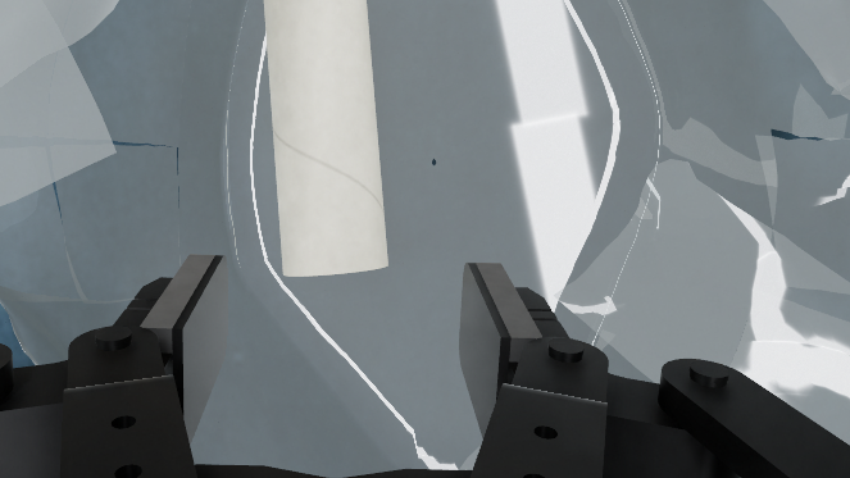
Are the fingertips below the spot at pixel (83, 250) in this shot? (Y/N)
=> Y
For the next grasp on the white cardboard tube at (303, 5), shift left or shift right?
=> left
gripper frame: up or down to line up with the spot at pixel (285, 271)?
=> down
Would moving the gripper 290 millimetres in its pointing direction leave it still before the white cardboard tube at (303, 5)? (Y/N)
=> N
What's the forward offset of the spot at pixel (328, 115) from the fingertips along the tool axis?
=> approximately 125 millimetres
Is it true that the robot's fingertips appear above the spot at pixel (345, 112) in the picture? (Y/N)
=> N
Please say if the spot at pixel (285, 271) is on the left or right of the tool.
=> left
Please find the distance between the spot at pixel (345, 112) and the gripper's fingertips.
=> approximately 129 millimetres
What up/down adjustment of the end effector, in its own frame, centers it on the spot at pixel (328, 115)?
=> up 19 millimetres
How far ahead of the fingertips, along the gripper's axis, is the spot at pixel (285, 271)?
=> approximately 121 millimetres
